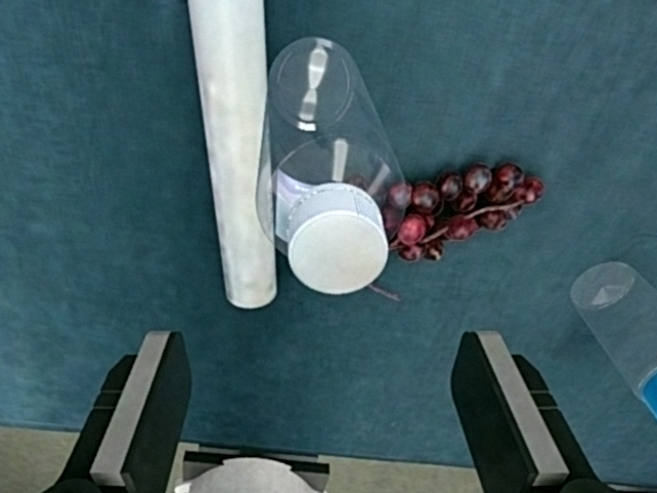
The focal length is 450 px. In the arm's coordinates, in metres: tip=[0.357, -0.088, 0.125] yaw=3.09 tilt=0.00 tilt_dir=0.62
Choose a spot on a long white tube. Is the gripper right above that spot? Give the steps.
Long white tube: pixel (232, 117)
Where the gripper would land: (318, 264)
Offset right in the image ≈ -0.046 m
Offset up in the image ≈ 0.002 m
Image right, in the arm's axes = (cos(yaw), sin(yaw)) = (cos(3.09), sin(3.09)) = (-0.999, 0.052)
Image up, in the arm's axes = (-sin(yaw), cos(yaw)) = (-0.052, -0.999)
Move = offset right × image right + offset up × image up = -0.046 × (-0.999, 0.052) + 0.002 × (-0.052, -0.999) = (0.046, -0.004) m
Goal = tip + move = (0.357, -0.088) + (0.046, -0.004) = (0.403, -0.092) m
Distance to move = √(0.046² + (-0.004)²) = 0.046 m
Lined up (within 0.02 m)? 0.046 ≥ 0.02, so no
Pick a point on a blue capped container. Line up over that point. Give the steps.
Blue capped container: pixel (606, 298)
Where the gripper would land: (318, 264)
Offset right in the image ≈ 0.218 m
Offset up in the image ≈ -0.132 m
Image right, in the arm's axes = (cos(yaw), sin(yaw)) = (cos(3.09), sin(3.09)) = (-0.999, 0.052)
Image up, in the arm's axes = (-sin(yaw), cos(yaw)) = (-0.052, -0.999)
Move = offset right × image right + offset up × image up = 0.218 × (-0.999, 0.052) + (-0.132) × (-0.052, -0.999) = (-0.211, 0.143) m
Goal = tip + move = (0.357, -0.088) + (-0.211, 0.143) = (0.146, 0.055) m
Distance to move = √((-0.211)² + 0.143²) = 0.255 m
Lined up to begin with (within 0.02 m)? 0.255 ≥ 0.02, so no
